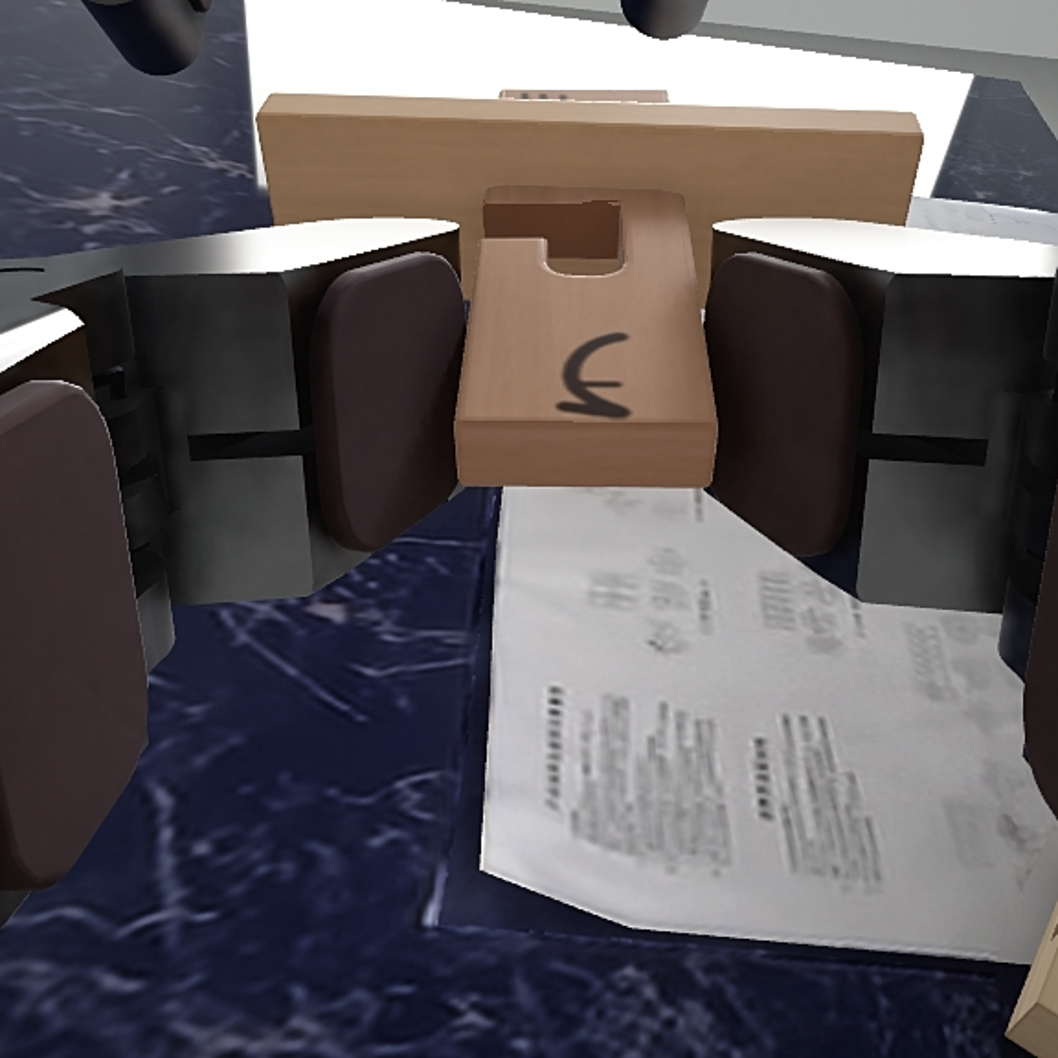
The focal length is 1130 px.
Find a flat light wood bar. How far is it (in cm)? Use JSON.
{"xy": [528, 397], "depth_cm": 12.3}
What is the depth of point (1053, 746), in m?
0.08
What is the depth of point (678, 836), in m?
0.29
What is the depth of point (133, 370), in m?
0.10
